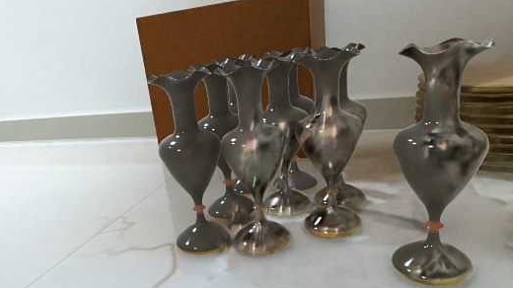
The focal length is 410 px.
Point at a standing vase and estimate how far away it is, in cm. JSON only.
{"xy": [444, 141], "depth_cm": 39.3}
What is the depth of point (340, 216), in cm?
57.7
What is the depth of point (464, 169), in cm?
39.9
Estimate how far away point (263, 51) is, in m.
0.88
